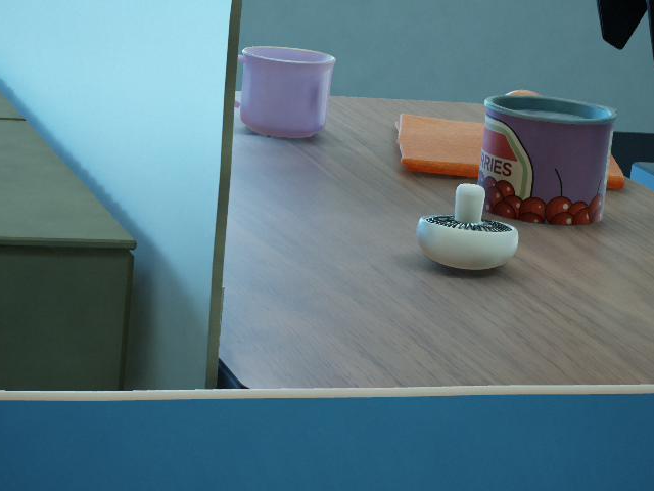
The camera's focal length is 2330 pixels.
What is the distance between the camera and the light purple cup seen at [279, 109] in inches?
About 50.9 inches.

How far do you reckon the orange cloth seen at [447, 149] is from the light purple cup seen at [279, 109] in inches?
About 3.8 inches.

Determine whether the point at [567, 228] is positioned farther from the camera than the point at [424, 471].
Yes.

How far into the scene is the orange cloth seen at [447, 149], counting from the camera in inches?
About 50.2 inches.

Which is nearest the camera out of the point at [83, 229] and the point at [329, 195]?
The point at [83, 229].

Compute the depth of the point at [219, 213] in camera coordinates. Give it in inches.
About 32.7 inches.

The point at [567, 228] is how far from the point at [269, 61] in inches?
About 9.1 inches.

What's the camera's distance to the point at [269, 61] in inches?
About 50.7 inches.

